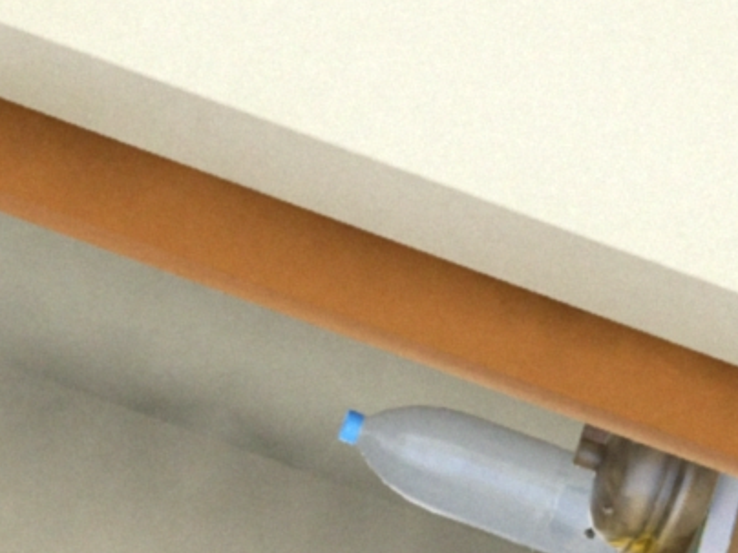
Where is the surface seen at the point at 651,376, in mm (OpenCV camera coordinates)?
(242, 86, 3338)

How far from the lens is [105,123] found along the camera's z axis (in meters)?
3.297

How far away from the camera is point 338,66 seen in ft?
10.618

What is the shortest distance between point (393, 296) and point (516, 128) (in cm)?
18.7

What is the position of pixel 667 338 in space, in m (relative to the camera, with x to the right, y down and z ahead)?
(0.257, 0.053, 3.349)

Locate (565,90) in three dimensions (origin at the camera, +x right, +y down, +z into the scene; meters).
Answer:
(0.165, -0.156, 3.271)

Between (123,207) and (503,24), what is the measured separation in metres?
0.355

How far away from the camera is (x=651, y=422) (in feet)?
10.898

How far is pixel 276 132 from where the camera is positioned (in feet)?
10.562

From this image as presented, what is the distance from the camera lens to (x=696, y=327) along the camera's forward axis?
130.45 inches

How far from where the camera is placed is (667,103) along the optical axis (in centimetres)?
328.6

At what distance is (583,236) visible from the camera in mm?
3225

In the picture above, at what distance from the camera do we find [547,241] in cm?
325.2

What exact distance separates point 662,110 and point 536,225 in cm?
15.4

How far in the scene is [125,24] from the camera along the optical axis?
10.535ft

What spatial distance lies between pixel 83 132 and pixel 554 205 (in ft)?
1.346

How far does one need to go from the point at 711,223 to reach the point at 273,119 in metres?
0.377

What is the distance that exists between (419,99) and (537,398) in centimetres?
29.0
